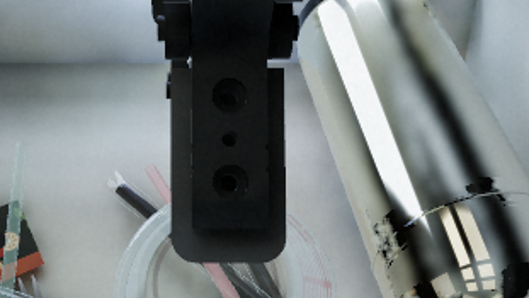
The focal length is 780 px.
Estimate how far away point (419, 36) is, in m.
0.348
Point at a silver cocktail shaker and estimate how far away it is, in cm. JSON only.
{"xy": [364, 62], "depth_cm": 34.7}
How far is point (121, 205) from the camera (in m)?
0.381
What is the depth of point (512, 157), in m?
0.311
